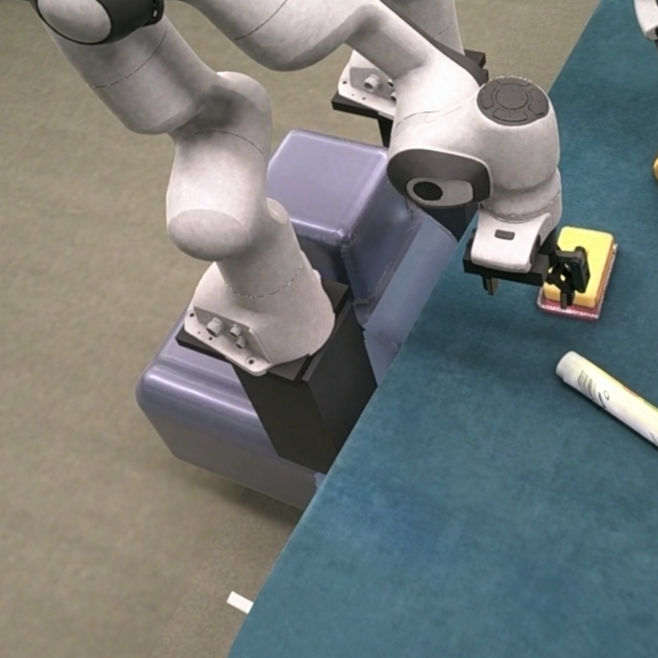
1. does the camera sit more than 2 m from the point at 626,391
(Y/N)
N
2. How far does the point at 572,534 lie from the point of view of this shot? (in metres) Tell me briefly.
That's 1.26 m.
3. What is the depth value of the point at 577,560? (in metres) Tell me briefly.
Maybe 1.25 m.
4. Can you tell how far the point at 560,574 is from the camera? (in metres) Tell me briefly.
Estimated at 1.24 m.
